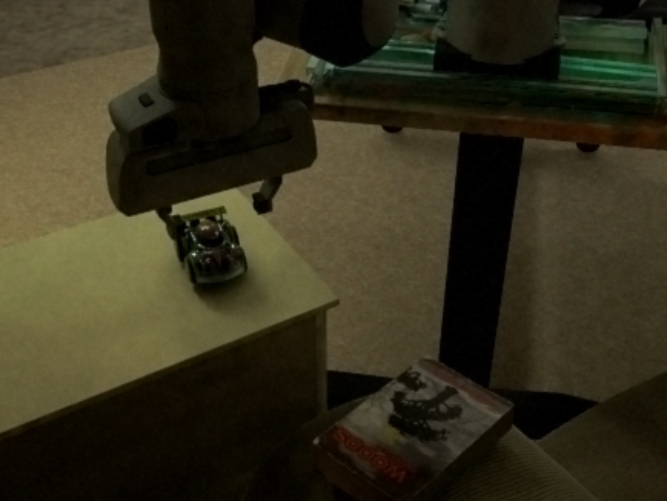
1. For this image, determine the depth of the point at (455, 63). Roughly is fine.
The photo places the point at (455, 63) at a depth of 1.3 metres.
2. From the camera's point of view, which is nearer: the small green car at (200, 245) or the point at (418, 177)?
Of the point at (418, 177) and the small green car at (200, 245), the one nearer the lens is the small green car at (200, 245).
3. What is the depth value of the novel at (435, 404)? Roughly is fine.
As far as I can tell, the novel at (435, 404) is 0.9 metres from the camera.
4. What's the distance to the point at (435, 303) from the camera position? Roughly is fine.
The distance between the lens and the point at (435, 303) is 2.1 metres.
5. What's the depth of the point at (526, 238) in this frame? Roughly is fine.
The photo places the point at (526, 238) at a depth of 2.3 metres.
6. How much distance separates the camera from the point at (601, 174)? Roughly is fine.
In camera coordinates, the point at (601, 174) has a depth of 2.5 metres.
